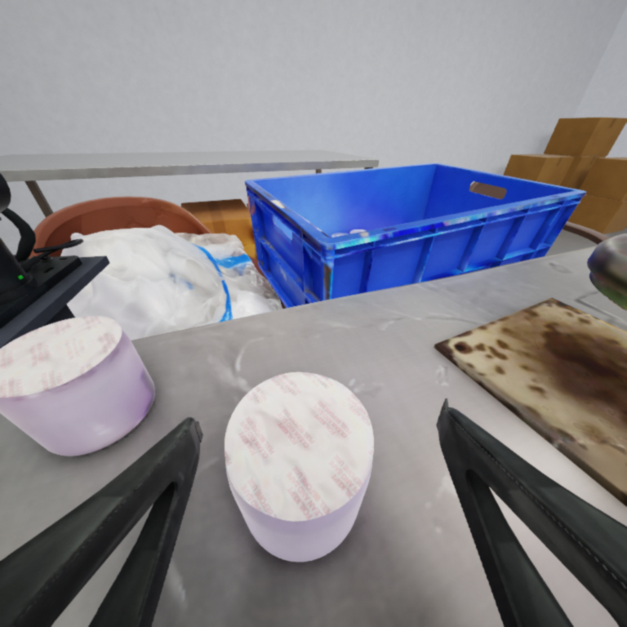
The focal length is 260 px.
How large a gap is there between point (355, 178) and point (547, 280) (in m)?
0.545

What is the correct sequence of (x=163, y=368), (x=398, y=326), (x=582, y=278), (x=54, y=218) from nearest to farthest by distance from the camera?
(x=163, y=368), (x=398, y=326), (x=582, y=278), (x=54, y=218)

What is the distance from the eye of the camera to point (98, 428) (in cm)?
14.5

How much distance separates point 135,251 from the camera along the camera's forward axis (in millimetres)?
596

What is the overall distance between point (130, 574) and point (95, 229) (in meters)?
0.988

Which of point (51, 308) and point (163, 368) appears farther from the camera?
point (51, 308)

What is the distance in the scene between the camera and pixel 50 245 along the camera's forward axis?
0.676 metres

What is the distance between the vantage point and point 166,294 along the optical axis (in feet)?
2.151

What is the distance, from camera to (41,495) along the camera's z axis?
0.446ft

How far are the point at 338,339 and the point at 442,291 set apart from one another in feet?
0.538

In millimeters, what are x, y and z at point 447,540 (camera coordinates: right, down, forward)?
(65, 110, 124)

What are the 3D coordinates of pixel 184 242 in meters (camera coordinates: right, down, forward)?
(-0.363, -0.199, 0.722)

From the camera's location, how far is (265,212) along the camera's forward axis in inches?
22.91

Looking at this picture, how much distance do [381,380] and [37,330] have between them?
228 millimetres

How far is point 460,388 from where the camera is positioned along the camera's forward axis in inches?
7.72

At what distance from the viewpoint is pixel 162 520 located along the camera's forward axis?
7.9 cm

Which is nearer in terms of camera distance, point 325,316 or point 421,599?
point 421,599
